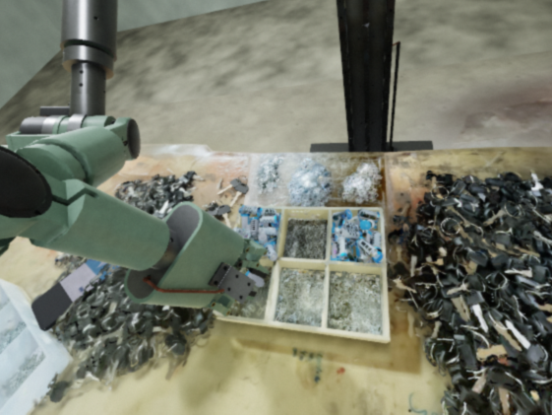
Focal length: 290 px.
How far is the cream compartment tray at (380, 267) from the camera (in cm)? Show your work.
Actual size ~ 18.6 cm
Opposite edges: (301, 331), (302, 207)
Size in pixels = sqrt((302 - 301)**2 + (331 - 207)**2) = 124 px
Distance = focal length * actual size / size in pixels = 290 * 18.6 / 124 = 43.5 cm
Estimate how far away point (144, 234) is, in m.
0.225
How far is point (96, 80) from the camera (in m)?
0.436
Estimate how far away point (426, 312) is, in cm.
37.3
